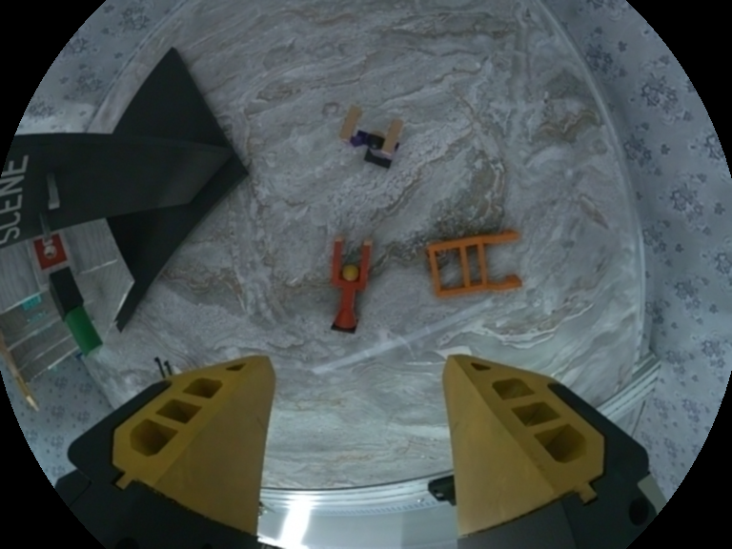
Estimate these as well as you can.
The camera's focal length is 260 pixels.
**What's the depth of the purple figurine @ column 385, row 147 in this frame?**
109 millimeters.

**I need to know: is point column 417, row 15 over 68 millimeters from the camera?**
Yes.

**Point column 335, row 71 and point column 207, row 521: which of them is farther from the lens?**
Point column 335, row 71.

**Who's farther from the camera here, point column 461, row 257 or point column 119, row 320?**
Point column 119, row 320.

